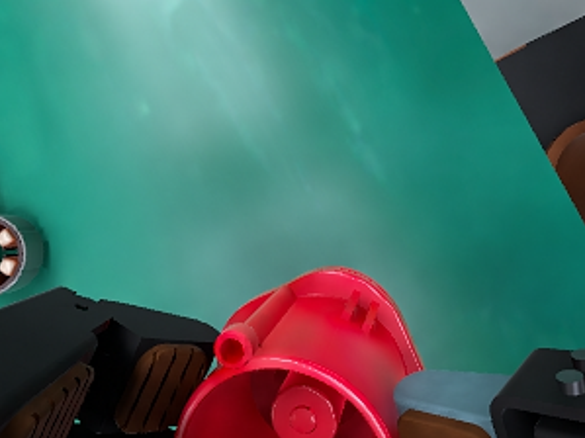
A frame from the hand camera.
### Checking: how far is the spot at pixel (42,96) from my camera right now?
~22.2 centimetres

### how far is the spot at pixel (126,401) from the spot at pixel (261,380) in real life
~4.8 centimetres

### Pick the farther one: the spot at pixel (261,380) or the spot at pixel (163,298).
the spot at pixel (163,298)

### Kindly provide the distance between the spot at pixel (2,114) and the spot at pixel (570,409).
~25.1 centimetres

